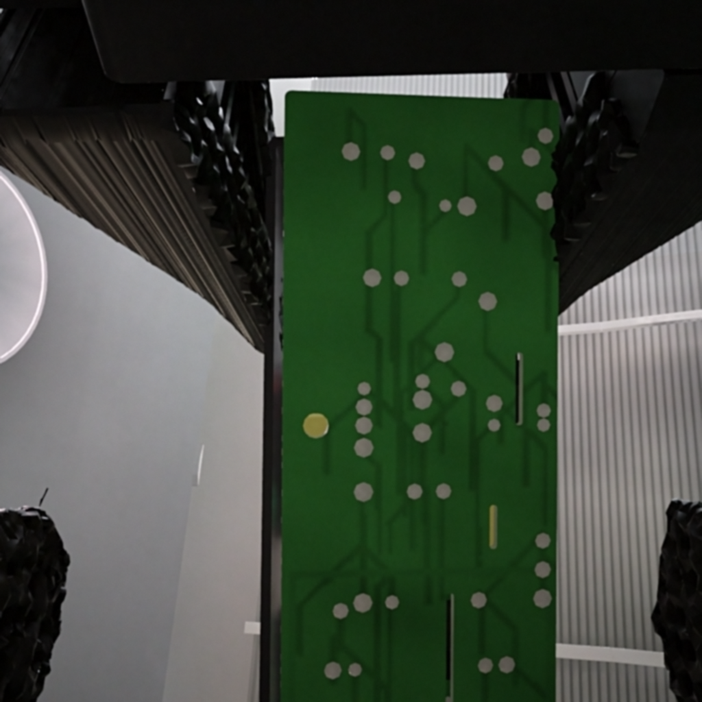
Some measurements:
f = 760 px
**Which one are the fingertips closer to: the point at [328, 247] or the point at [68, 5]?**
the point at [328, 247]

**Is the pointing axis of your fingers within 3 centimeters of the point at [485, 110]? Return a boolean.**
false

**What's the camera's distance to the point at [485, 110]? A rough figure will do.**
around 10 centimeters

